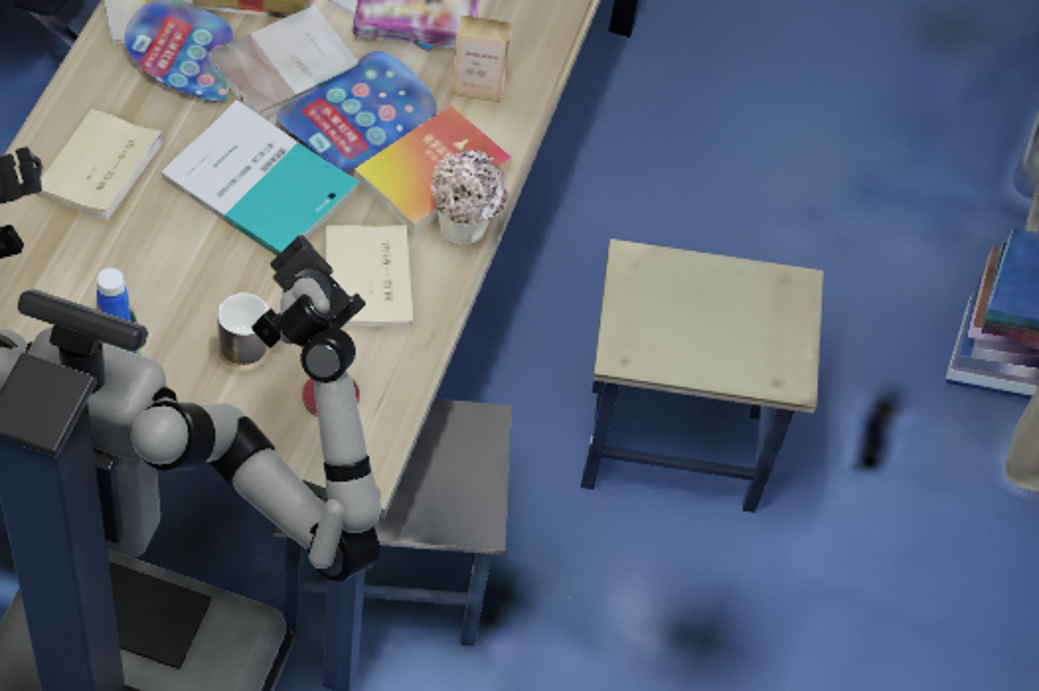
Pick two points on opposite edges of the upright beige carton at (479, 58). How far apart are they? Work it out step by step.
Actual span ≈ 9.2 cm
Endpoints: (454, 55), (507, 62)
Span in the image = √((507 - 454)² + (62 - 55)²) = 53 px
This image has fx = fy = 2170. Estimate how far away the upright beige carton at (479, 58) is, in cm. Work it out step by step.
Distance = focal length · actual span / span in the image = 2170 · 9.2 / 53 = 376.7 cm
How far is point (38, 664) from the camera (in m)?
3.427
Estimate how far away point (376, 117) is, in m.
3.737
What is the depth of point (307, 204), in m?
3.641
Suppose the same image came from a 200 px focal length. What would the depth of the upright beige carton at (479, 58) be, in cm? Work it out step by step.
Distance = focal length · actual span / span in the image = 200 · 9.2 / 53 = 34.7 cm
